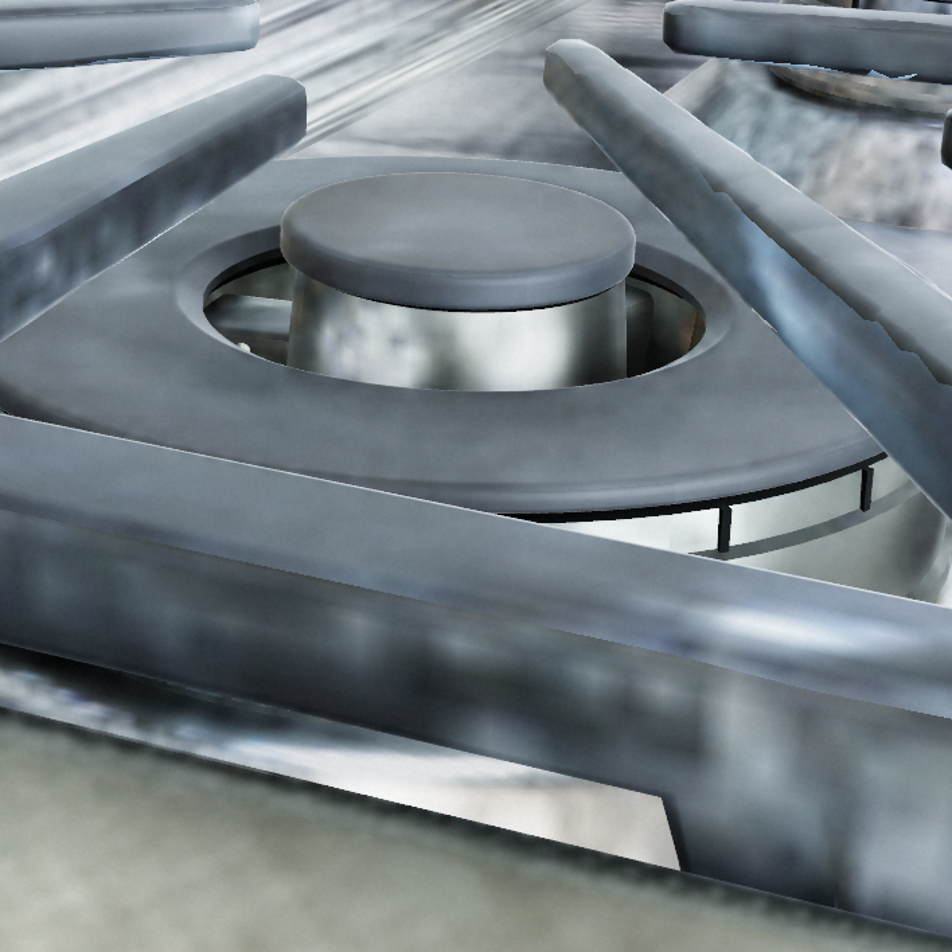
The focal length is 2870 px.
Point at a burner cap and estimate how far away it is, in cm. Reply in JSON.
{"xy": [389, 233], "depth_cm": 31.2}
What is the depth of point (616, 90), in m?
0.27
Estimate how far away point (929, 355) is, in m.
0.21
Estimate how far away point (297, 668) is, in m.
0.17
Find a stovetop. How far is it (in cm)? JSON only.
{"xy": [917, 811], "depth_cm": 15.5}
